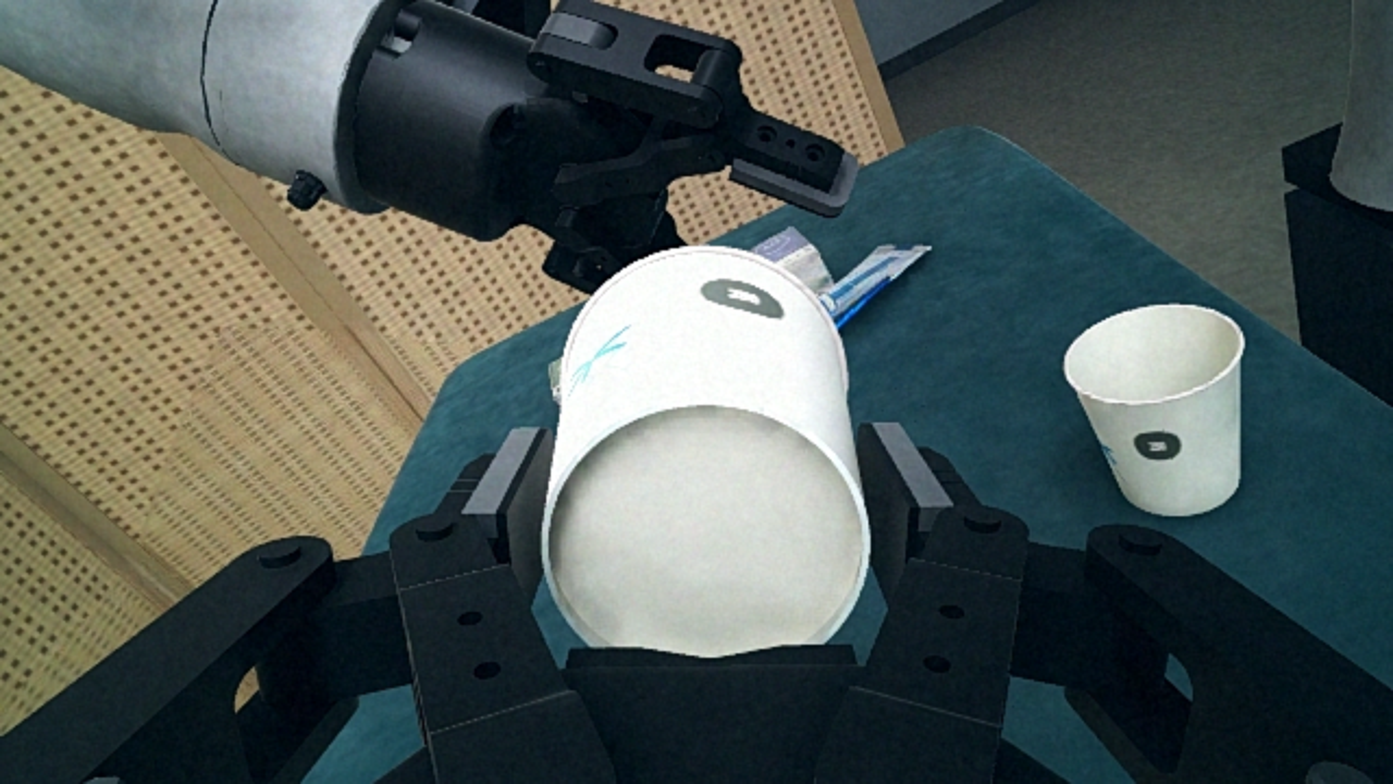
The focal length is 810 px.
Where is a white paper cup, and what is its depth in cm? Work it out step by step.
Position in the image: (1161, 434)
Edge pixels: (1154, 304), (1154, 513)
Apparent size = 513 - 304 = 209 px
True size ≈ 10.0 cm
Depth = focal length · true size / apparent size = 810 · 10.0 / 209 = 38.8 cm
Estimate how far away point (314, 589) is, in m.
0.102
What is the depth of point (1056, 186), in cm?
69.7
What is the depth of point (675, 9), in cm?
130.0
